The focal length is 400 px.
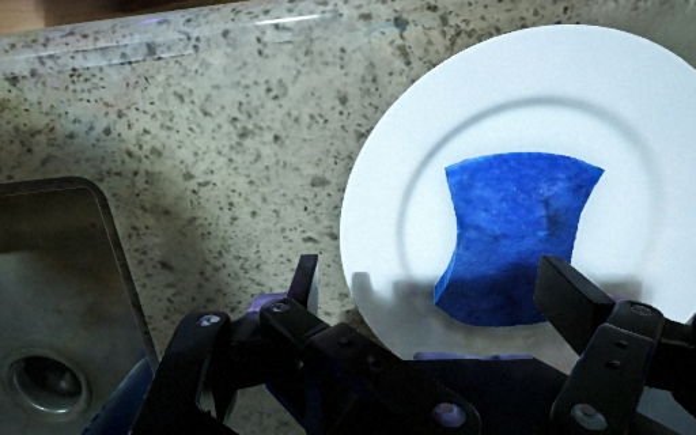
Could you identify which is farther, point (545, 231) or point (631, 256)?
point (631, 256)

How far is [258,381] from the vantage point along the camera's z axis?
4.49 inches

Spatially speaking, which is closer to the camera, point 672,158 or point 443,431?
point 443,431

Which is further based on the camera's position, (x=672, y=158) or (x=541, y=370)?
(x=672, y=158)

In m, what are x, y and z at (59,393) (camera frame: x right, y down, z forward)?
(-0.388, 0.237, 0.538)

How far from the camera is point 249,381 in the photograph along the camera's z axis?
113 mm

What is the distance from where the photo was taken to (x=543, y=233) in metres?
0.223

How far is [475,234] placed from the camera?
0.224 meters

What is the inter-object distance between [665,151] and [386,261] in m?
0.163

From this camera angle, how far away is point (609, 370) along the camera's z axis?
0.275ft

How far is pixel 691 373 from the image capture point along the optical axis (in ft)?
0.361

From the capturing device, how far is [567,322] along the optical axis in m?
0.137

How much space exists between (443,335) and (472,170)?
112 mm

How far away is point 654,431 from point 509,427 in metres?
0.028

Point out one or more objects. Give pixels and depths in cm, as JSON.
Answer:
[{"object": "blue sponge", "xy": [549, 203], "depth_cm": 21.7}]

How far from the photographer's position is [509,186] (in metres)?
0.215

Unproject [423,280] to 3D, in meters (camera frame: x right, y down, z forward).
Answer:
(0.048, 0.041, 0.257)

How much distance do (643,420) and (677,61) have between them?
0.631 ft
